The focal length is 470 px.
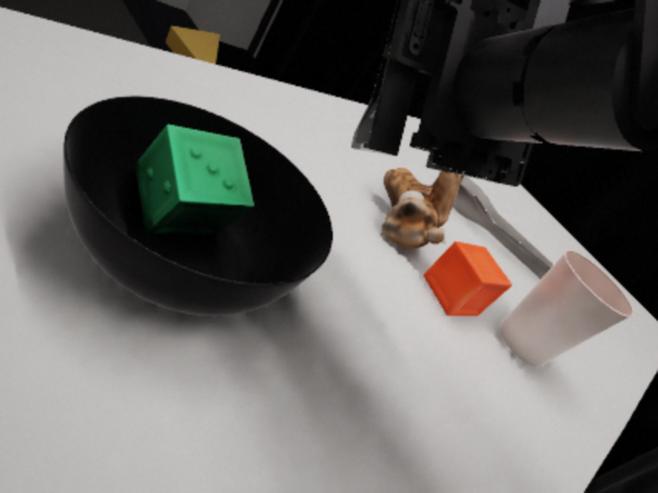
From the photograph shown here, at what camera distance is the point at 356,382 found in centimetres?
34.0

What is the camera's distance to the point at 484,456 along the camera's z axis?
13.99 inches

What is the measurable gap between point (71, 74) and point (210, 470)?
35.8cm

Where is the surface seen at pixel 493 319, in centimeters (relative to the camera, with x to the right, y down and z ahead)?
(18.5, 8.2, 51.5)

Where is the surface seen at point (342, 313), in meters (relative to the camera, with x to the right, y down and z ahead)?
(0.012, 0.055, 0.387)

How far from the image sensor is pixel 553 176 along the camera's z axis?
1.174 metres

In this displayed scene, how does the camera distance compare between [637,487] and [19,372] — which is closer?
[19,372]

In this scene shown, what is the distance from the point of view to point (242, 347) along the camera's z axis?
0.310 m

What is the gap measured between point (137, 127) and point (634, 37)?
0.980 ft

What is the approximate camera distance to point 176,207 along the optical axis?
297 mm

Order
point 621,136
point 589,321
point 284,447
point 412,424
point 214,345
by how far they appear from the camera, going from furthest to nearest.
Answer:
point 589,321
point 412,424
point 214,345
point 284,447
point 621,136

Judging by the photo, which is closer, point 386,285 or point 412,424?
point 412,424

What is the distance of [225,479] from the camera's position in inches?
9.66

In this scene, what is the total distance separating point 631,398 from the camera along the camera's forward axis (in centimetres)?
56.0

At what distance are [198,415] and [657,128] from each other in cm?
26.3

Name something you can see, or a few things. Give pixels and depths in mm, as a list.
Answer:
- green block (193, 185): 302 mm
- orange-red block (467, 290): 451 mm
- brown striped plush toy (421, 211): 493 mm
- pinkish cup (600, 302): 416 mm

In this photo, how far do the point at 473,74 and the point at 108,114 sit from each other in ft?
0.747

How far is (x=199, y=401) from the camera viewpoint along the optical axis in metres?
0.268
